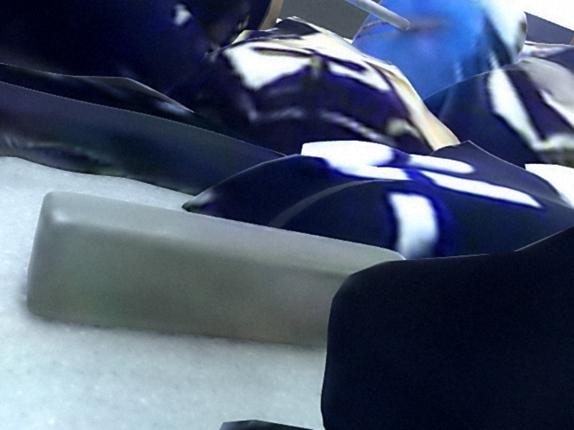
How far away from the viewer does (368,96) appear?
831 millimetres

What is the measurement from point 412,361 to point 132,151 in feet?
1.714

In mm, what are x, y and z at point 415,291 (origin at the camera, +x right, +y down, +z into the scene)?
(36, 22, 187)

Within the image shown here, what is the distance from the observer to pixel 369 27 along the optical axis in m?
1.254

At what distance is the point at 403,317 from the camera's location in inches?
7.02

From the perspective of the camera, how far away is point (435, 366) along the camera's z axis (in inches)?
6.36

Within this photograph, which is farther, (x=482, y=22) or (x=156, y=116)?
(x=482, y=22)

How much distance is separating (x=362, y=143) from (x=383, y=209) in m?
0.172

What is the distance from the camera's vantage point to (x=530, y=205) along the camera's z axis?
0.683m

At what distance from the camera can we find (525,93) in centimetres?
105.3

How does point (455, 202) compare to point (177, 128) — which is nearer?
point (455, 202)

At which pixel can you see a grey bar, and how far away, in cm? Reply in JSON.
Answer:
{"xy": [279, 292], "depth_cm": 44.6}

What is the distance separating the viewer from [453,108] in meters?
1.062

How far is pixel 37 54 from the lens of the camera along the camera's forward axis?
757 mm

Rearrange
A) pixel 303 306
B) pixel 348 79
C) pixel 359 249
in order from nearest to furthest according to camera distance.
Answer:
pixel 303 306 → pixel 359 249 → pixel 348 79

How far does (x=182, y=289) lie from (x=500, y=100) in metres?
0.772

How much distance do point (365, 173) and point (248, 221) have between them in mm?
131

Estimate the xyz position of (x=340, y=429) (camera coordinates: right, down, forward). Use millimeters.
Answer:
(16, 63, 188)
